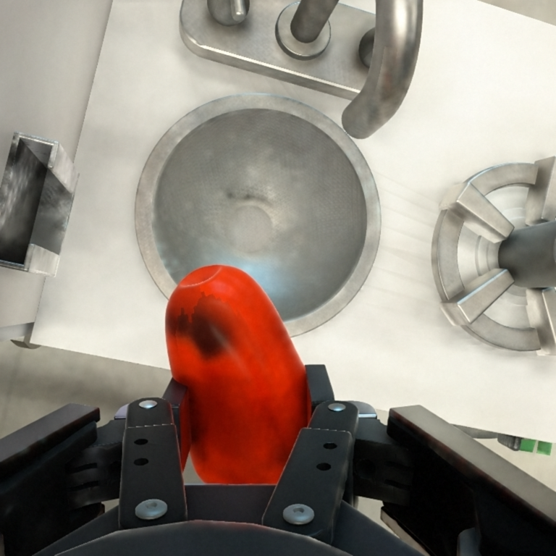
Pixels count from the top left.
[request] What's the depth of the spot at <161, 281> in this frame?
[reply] 36.5 centimeters
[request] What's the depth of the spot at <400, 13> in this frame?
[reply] 23.3 centimeters
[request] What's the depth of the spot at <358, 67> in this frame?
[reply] 37.9 centimeters
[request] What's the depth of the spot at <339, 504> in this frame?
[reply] 10.8 centimeters
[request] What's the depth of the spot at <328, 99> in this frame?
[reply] 39.2 centimeters
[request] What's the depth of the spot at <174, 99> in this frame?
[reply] 37.3 centimeters
